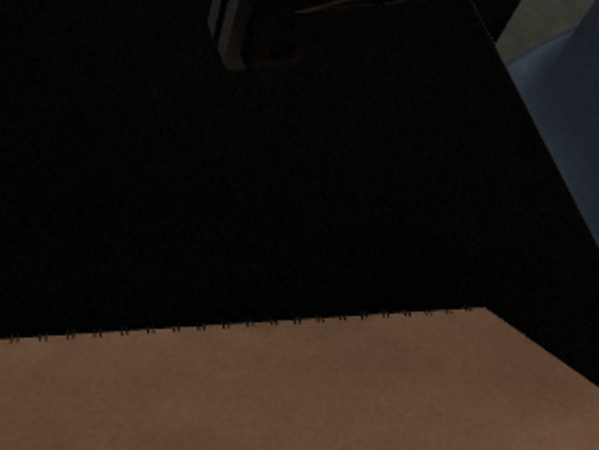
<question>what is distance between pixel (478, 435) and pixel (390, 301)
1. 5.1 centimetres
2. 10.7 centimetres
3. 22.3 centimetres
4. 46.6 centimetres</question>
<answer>2</answer>
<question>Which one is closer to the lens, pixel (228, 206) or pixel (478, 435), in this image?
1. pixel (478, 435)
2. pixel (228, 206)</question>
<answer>1</answer>
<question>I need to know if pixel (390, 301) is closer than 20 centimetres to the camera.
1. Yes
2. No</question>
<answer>2</answer>
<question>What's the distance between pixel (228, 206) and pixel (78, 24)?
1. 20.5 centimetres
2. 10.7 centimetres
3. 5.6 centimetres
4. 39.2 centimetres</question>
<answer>2</answer>
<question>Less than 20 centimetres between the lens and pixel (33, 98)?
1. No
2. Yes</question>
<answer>1</answer>
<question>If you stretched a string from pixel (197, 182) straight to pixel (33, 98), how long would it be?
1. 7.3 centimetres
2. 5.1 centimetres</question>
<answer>1</answer>
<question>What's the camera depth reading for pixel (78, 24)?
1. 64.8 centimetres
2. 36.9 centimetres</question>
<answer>2</answer>
